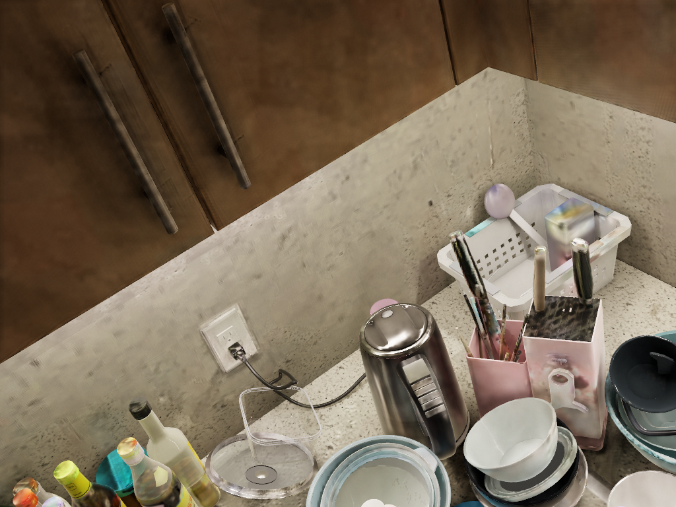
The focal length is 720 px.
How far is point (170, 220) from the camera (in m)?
0.744
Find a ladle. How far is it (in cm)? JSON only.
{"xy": [502, 201], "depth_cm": 142.2}
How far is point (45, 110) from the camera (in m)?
0.670
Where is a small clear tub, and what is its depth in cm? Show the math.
Position in the image: (284, 424)
Edge pixels: (245, 428), (318, 420)
Size in pixels = √((318 - 245)² + (428 - 420)²) = 73 px
True size ≈ 13.0 cm
Depth = focal length · true size / size in pixels = 720 · 13.0 / 73 = 128.2 cm
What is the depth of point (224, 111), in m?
0.769
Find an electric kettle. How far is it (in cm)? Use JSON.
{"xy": [430, 405], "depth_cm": 105.3}
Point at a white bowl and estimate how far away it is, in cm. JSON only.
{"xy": [533, 436], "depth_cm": 111.2}
